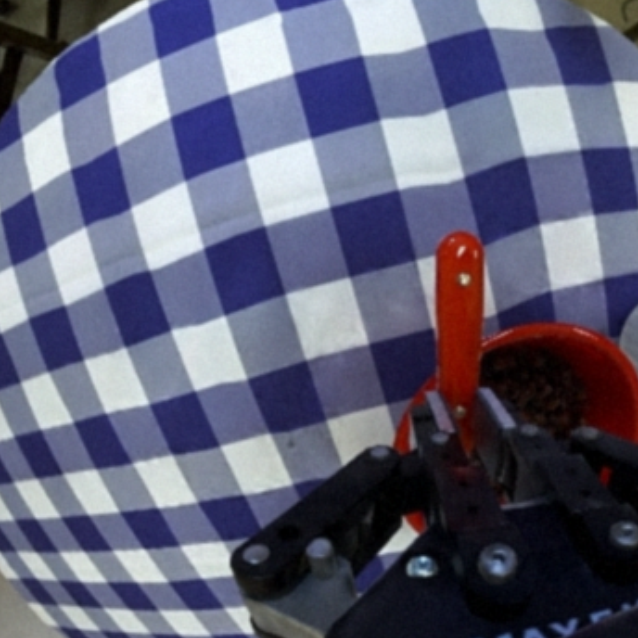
Between the point at x=440, y=334 and the red bowl near x=588, y=357, the one lying at greater depth is the red bowl near x=588, y=357.
Between the point at x=635, y=405 and the point at x=399, y=533, the one lying at greater depth is the point at x=399, y=533.
Between the point at x=106, y=622 and the point at x=145, y=382, the one lying at greater depth is the point at x=106, y=622.
Between the point at x=510, y=143 and the point at x=501, y=472, the one lying at greater depth is the point at x=510, y=143.
The estimated distance from the point at x=501, y=472 to the point at x=440, y=334 is 5.3 cm.
